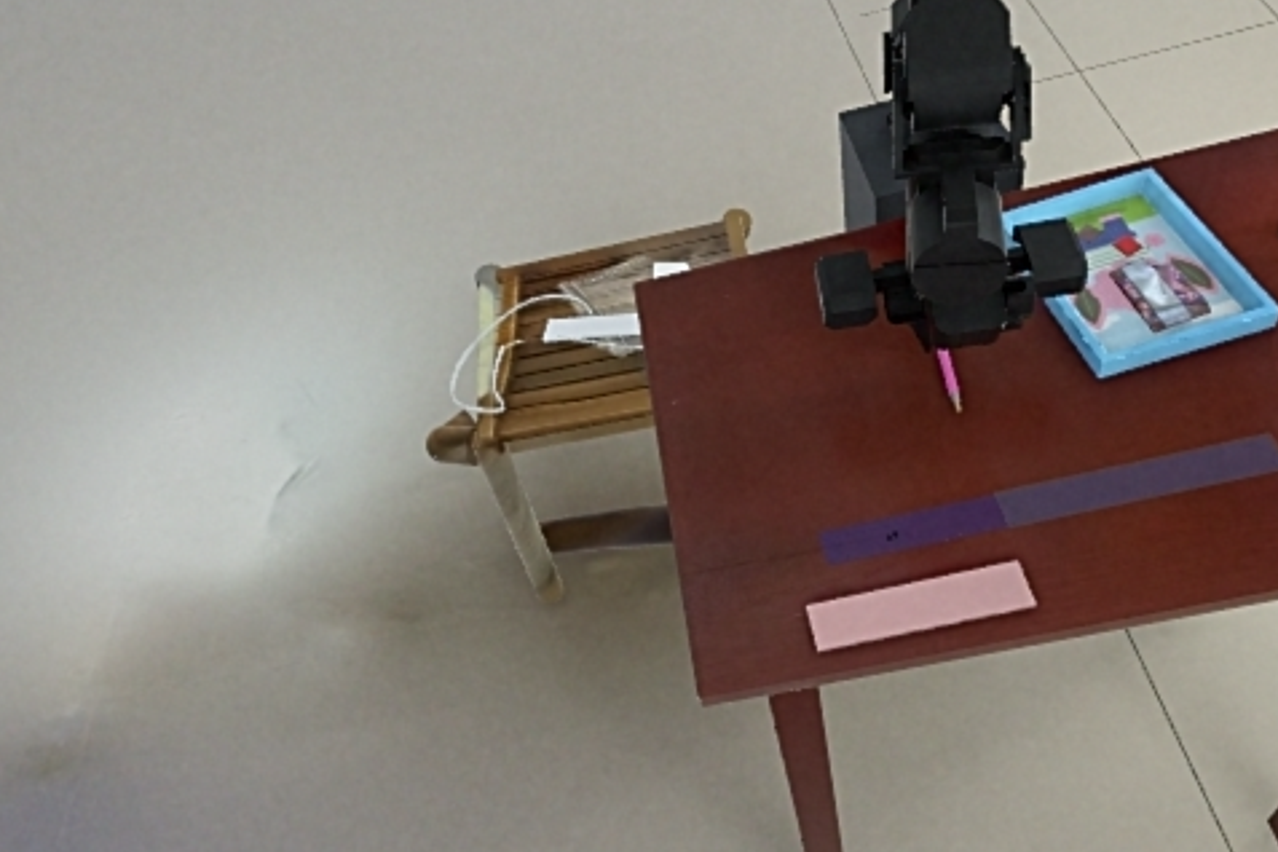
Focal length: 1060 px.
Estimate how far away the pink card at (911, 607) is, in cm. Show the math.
Actual span ≈ 14.8 cm
Edge pixels: (812, 629), (1025, 583)
Apparent span = sqrt((1025 - 812)^2 + (629 - 583)^2) = 218 px
Depth = focal length * actual span / apparent span = 1060 * 14.8 / 218 = 72.0 cm
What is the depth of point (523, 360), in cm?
146.8
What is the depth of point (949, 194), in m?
0.65
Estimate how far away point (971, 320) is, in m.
0.72
